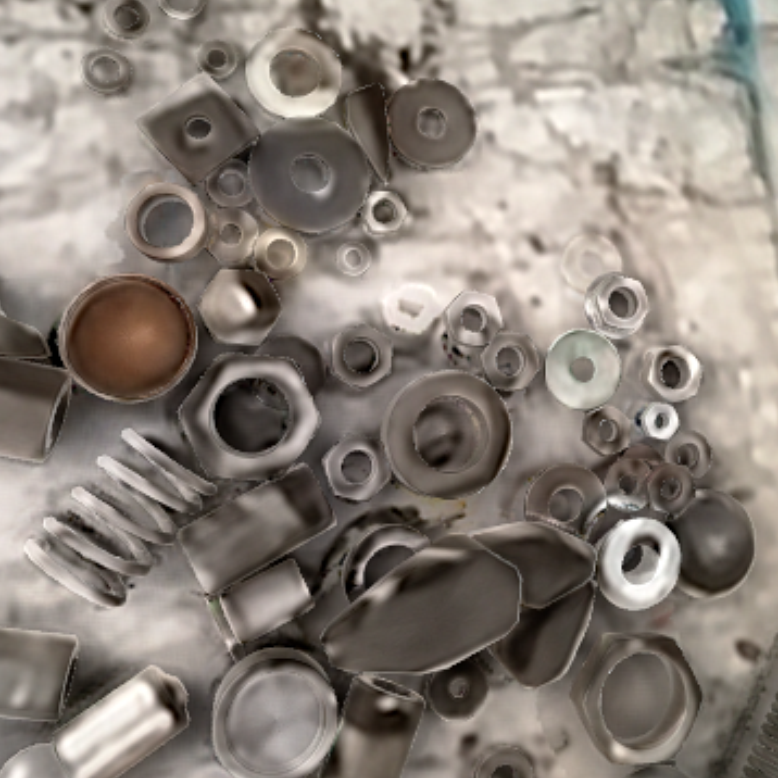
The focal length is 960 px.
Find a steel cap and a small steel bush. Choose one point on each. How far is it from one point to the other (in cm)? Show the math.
Steel cap: at (253, 722), depth ≈ 18.1 cm
Small steel bush: at (146, 194), depth ≈ 19.0 cm
Gap across the image ≈ 10.3 cm
Depth gap = 19.0 - 18.1 = 0.9 cm
Total distance = sqrt(gap across the image^2 + depth gap^2) = sqrt(10.3^2 + 0.9^2) = 10.3 cm
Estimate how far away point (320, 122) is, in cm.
20.6
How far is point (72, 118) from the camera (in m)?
0.196
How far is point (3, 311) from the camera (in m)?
0.187
